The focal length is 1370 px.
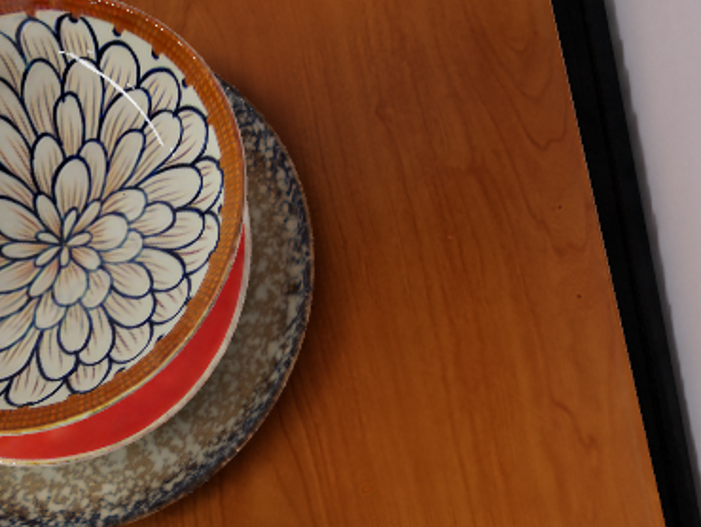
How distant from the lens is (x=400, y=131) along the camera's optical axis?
2.488 feet

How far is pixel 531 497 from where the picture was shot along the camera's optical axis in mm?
700

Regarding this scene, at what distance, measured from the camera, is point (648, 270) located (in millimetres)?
737

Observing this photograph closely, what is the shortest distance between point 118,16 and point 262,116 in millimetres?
144

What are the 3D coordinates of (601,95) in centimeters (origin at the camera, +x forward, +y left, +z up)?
(76.5, -14.1, 9.4)

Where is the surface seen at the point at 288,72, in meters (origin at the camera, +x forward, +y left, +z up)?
(0.775, 0.035, 0.108)

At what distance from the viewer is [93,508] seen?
2.340ft

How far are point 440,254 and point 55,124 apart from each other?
219 mm

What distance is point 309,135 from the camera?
2.508 feet

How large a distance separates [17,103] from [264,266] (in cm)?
16.4

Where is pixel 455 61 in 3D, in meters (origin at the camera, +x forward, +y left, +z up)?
(0.765, -0.059, 0.113)

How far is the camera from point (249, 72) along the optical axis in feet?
2.554

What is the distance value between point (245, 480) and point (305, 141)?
0.190m

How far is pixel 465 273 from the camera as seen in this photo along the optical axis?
73.4 cm

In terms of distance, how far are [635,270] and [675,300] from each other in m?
0.040

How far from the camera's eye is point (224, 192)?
594 mm

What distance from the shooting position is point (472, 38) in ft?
2.515
